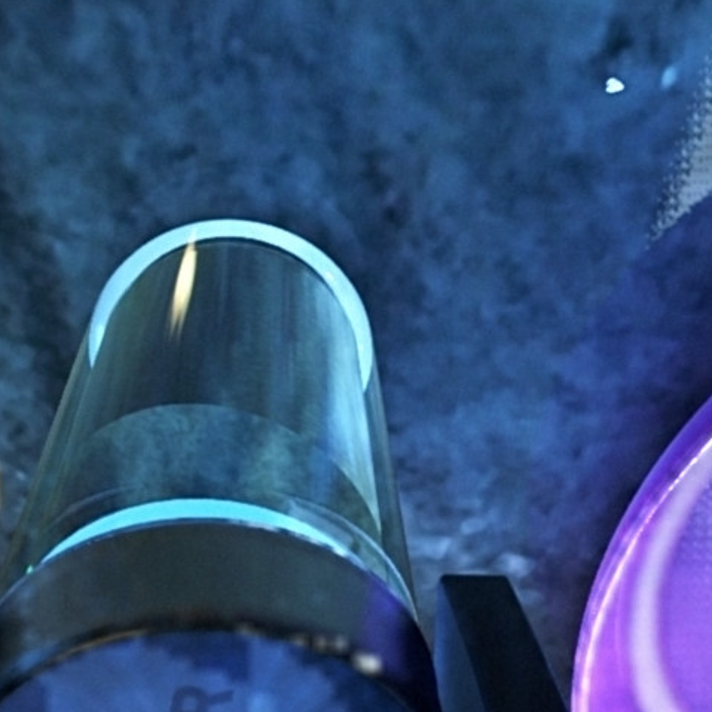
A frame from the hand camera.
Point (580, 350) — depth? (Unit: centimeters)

around 19.3 centimeters

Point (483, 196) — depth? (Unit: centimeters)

around 17.8 centimeters

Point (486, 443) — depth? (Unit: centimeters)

around 20.3 centimeters

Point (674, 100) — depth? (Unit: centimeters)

around 17.1 centimeters

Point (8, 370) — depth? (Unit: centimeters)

around 19.1 centimeters

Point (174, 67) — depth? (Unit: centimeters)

around 16.4 centimeters

